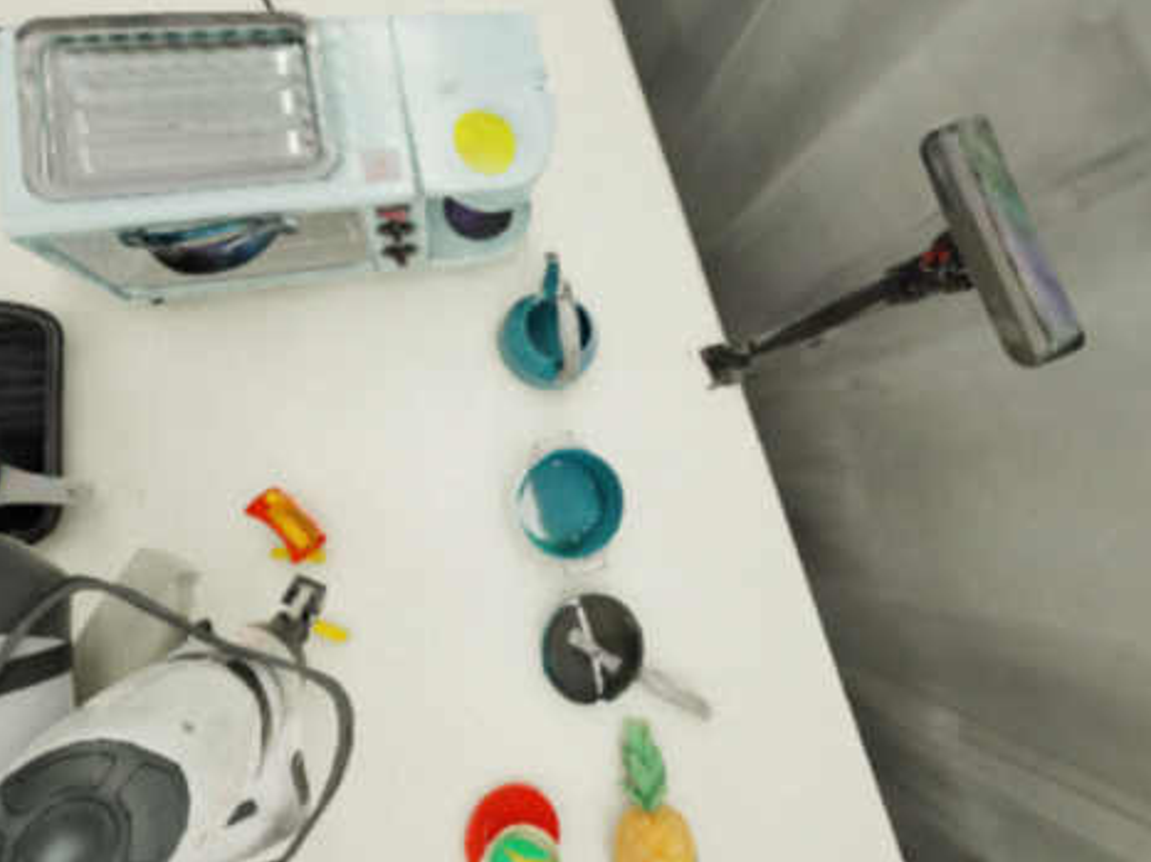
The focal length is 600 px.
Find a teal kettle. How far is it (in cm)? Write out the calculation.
Position in the image: (534, 327)
Opposite edges: (516, 301), (595, 359)
Apparent size = √((595 - 516)² + (359 - 301)²) = 98 px
Actual size ≈ 11.1 cm
Distance = focal length × actual size / apparent size = 600 × 11.1 / 98 = 68.0 cm
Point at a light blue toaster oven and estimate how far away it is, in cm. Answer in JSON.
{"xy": [421, 188], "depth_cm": 53.6}
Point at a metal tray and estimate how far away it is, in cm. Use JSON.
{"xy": [201, 85], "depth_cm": 51.2}
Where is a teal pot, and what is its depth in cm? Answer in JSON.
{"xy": [584, 512], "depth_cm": 69.8}
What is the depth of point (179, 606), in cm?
38.8
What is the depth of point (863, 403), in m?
0.801
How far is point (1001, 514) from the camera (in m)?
0.638
